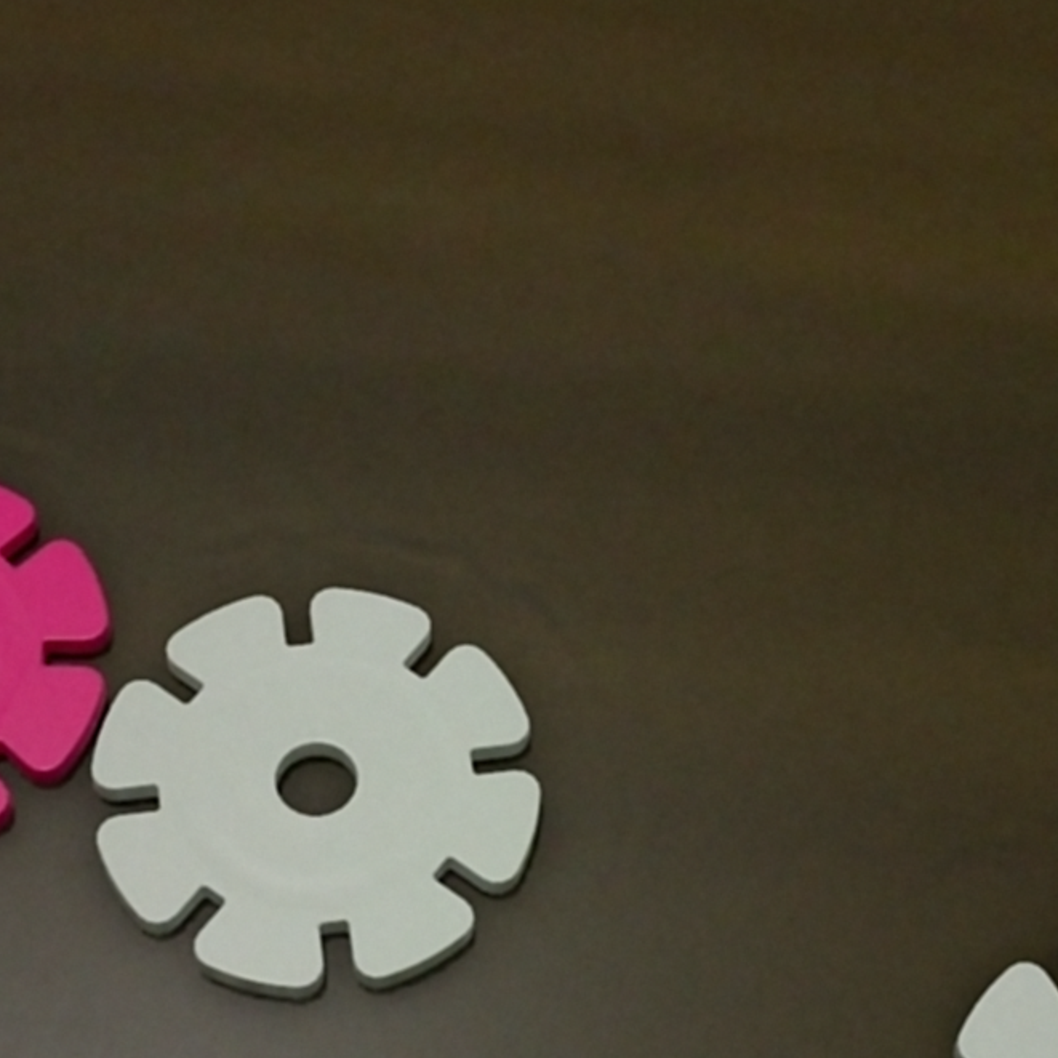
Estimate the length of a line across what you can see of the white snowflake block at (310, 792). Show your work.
Physical size: about 2.6 cm
Edge pixels: (108, 818), (473, 772)
Size in pixels = sqrt((473 - 108)^2 + (818 - 772)^2) = 368 px
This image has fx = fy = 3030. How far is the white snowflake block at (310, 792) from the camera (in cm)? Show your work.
Distance from the camera = focal length * physical size / size in pixels = 3030 * 2.6 / 368 = 21.4 cm
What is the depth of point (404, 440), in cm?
23.7
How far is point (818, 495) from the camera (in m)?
0.237
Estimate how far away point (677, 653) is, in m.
0.228
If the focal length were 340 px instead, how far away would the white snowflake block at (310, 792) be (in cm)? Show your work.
Distance from the camera = focal length * physical size / size in pixels = 340 * 2.6 / 368 = 2.4 cm
